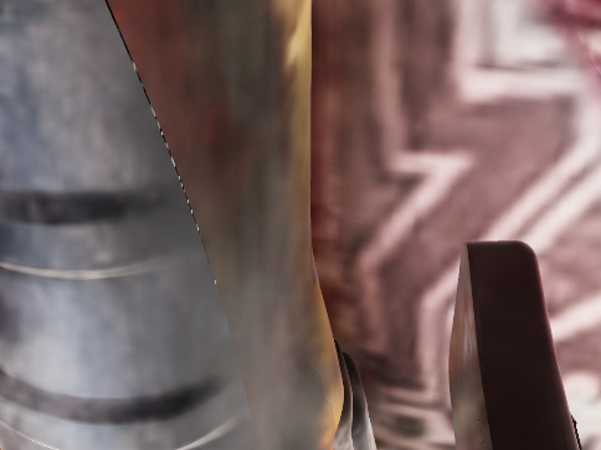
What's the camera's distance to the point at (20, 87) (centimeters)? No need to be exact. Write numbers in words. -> nine centimetres
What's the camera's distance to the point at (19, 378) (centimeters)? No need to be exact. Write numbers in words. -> eleven centimetres
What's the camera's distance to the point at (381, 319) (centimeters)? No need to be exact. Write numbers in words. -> fourteen centimetres
